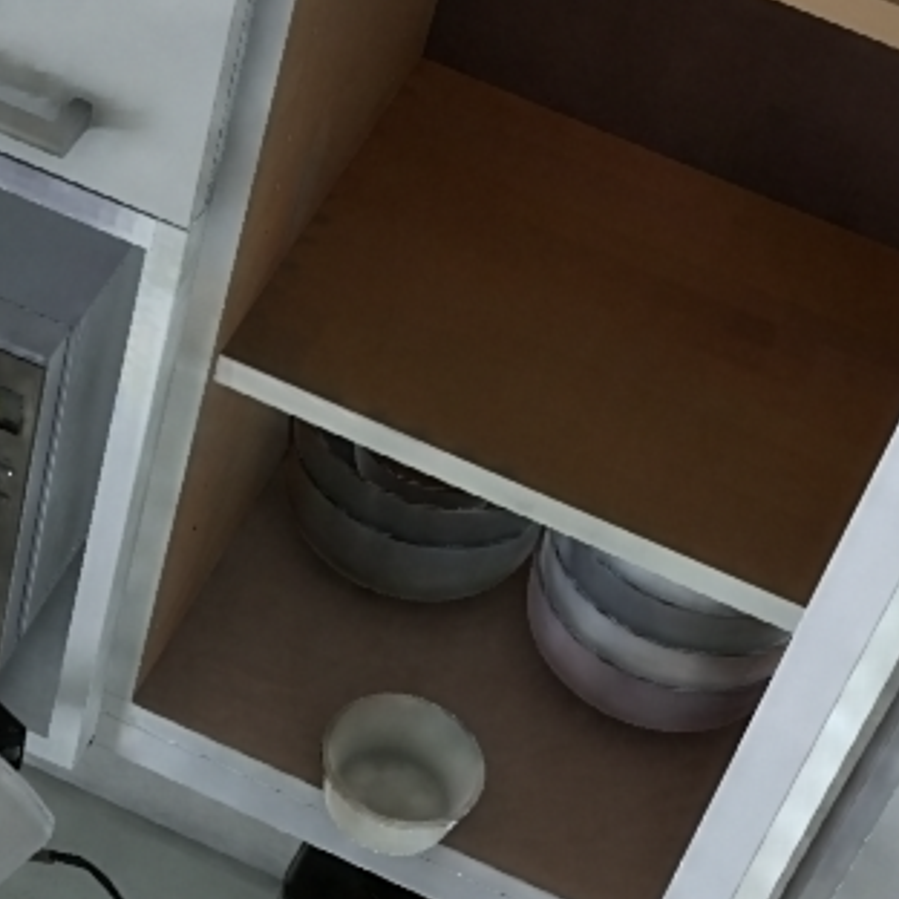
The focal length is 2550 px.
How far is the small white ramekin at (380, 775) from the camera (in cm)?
147.3
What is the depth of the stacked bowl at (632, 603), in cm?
146.8
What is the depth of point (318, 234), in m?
1.374
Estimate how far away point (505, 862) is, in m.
1.442
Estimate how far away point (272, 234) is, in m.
1.300
